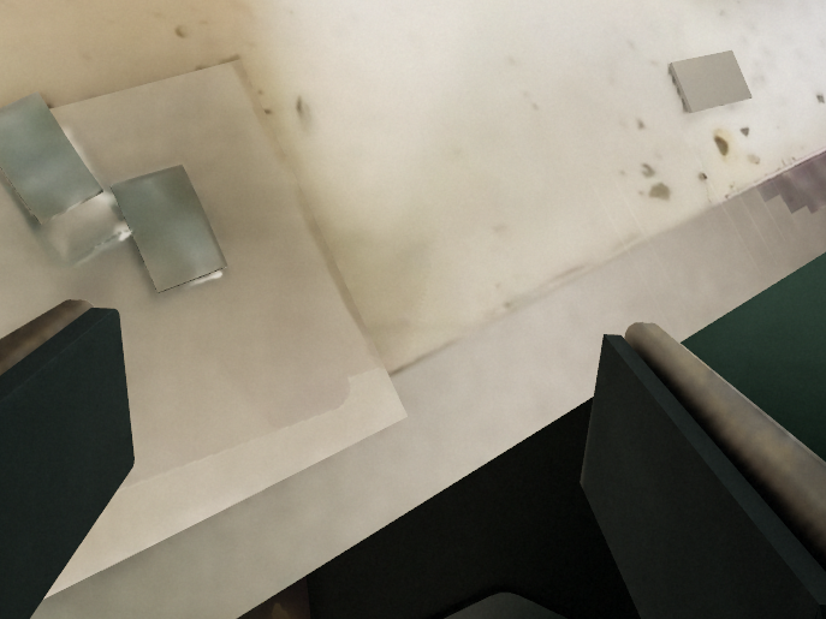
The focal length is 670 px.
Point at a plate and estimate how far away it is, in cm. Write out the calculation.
Pixel: (21, 130)
Opposite edges: (3, 107), (71, 208)
Size in the image = √((71 − 3)² + (208 − 107)²) = 122 px
True size ≈ 3.3 cm
Depth = focal length × true size / size in the image = 670 × 3.3 / 122 = 18.1 cm
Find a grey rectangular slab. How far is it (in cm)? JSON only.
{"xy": [717, 70], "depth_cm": 26.3}
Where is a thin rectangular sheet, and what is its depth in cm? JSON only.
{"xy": [267, 332], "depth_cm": 18.9}
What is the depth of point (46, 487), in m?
0.063
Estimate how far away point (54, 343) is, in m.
0.068
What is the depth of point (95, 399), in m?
0.073
